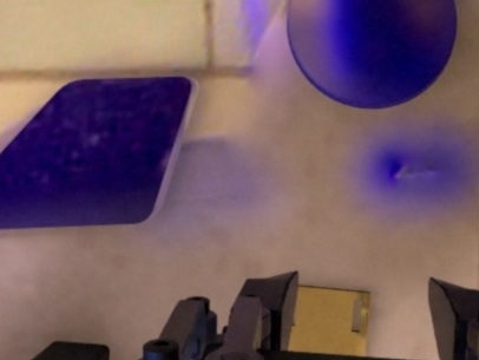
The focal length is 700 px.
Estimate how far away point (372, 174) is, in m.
0.28
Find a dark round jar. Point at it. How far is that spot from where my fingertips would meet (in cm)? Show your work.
Where the fingertips would meet: at (363, 284), depth ≈ 24.0 cm
Dark round jar: at (346, 26), depth ≈ 24.3 cm
Ahead = object depth - fingertip depth = 24.3 - 24.0 = 0.3 cm
Right of the fingertips ≈ -0.6 cm
Down from the fingertips ≈ -8.8 cm
Distance = sqrt(ahead^2 + right^2 + down^2) = sqrt(0.3^2 + (-0.6)^2 + (-8.8)^2) = 8.8 cm
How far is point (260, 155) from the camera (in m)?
0.28
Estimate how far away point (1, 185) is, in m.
0.28
